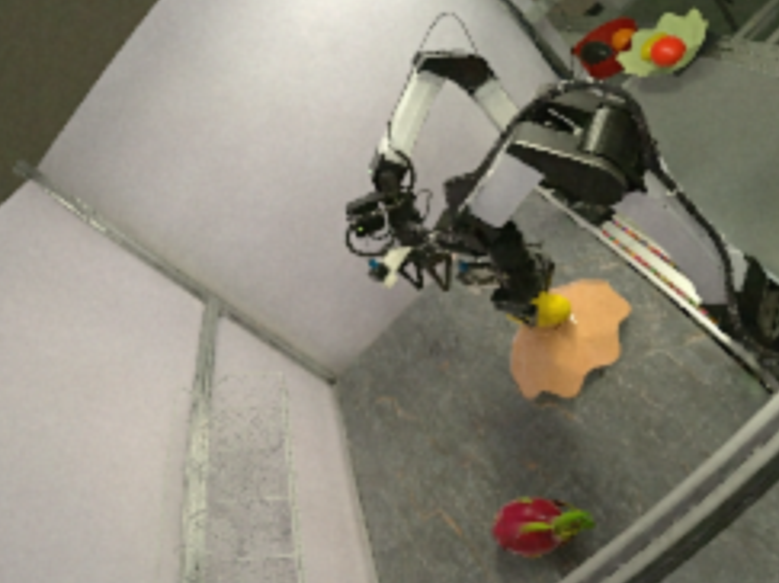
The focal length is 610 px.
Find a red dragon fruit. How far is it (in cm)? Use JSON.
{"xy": [533, 523], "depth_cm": 79.1}
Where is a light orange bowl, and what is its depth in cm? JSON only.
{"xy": [533, 363], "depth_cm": 100.8}
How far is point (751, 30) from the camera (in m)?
1.102
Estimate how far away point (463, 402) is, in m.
1.173
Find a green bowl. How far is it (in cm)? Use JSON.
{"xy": [687, 30], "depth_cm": 121.1}
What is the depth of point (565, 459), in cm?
91.3
